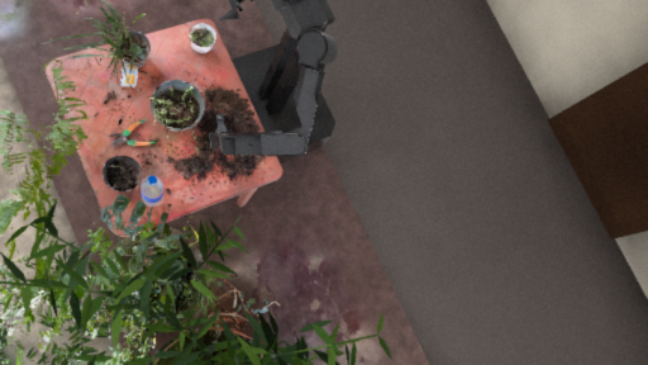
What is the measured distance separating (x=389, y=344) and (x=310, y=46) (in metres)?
1.873

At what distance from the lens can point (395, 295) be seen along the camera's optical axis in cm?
340.9

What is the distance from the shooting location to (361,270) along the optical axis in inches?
133.60

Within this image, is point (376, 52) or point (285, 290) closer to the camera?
point (285, 290)

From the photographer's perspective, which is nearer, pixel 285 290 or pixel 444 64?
pixel 285 290

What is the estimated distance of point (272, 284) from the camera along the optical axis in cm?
322.2

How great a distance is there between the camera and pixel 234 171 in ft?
8.479

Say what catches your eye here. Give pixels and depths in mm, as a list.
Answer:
- grey plant pot [172, 84]: 2514 mm
- black plant pot [110, 161]: 2361 mm
- clear plastic bottle [152, 197]: 2274 mm

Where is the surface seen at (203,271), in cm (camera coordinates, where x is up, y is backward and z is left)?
(-31.1, -205.9, 42.2)

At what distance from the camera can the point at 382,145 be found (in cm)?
364.5

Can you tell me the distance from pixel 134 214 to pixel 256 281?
1.177 meters

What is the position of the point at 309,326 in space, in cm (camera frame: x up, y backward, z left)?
(-52.3, -214.8, 5.3)

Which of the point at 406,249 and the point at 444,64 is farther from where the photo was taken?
the point at 444,64

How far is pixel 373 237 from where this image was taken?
346.8cm

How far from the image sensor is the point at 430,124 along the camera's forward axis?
3778mm

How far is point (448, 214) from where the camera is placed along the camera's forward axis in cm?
364.3

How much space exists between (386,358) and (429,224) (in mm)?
832

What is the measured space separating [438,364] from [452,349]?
0.411ft
